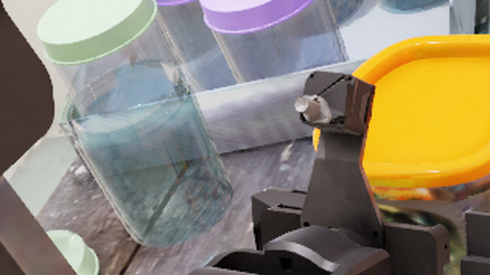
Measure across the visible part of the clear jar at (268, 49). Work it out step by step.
Real size ≈ 9.0 cm
Edges: (228, 66), (337, 21)
Size in the image = √((337 - 228)² + (66 - 21)²) = 118 px
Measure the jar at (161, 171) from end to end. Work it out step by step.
Real size ≈ 14.0 cm
Edges: (110, 70), (194, 237)
Size in the image = √((194 - 110)² + (237 - 70)²) = 187 px
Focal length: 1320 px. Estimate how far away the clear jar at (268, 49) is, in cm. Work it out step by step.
Distance = focal length · real size / size in the image = 1320 · 9.0 / 118 = 100.7 cm
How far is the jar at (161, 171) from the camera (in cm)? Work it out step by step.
Distance = focal length · real size / size in the image = 1320 · 14.0 / 187 = 98.8 cm
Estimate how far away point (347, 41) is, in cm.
111.5
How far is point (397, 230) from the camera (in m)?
0.63
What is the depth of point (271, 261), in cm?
61.2
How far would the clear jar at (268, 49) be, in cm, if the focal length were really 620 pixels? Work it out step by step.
Distance = focal length · real size / size in the image = 620 · 9.0 / 118 = 47.3 cm
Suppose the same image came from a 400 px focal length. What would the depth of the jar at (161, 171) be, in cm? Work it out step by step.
Distance = focal length · real size / size in the image = 400 · 14.0 / 187 = 29.9 cm
